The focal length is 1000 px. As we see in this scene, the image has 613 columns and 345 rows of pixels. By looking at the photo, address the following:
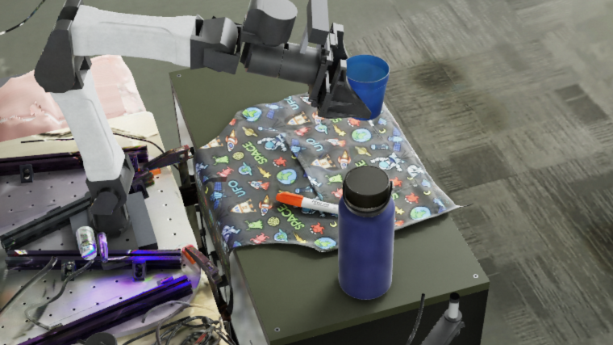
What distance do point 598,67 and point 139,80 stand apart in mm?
1528

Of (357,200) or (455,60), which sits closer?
(357,200)

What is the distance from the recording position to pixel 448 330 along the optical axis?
4.471 feet

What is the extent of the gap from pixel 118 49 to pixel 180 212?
1.437 ft

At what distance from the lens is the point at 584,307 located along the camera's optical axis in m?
2.623

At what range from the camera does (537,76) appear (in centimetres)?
333.5

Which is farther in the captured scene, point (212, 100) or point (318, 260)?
point (212, 100)

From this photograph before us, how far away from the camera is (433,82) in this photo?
3329 millimetres

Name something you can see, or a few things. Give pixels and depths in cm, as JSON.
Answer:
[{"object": "blue cup", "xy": [371, 69], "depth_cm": 159.2}, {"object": "water bottle", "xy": [372, 271], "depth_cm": 162.6}]

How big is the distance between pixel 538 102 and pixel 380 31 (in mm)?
632

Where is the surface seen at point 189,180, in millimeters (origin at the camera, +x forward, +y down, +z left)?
(2000, 16, 233)

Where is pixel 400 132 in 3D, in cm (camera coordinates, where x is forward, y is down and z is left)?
(199.3, -8.0, -18.6)

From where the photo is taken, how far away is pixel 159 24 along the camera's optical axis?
1504mm

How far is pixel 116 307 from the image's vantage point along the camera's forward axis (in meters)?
1.665

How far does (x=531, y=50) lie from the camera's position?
11.283ft

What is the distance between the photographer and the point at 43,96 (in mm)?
2201

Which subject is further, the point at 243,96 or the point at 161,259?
the point at 243,96

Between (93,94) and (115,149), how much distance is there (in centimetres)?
12.0
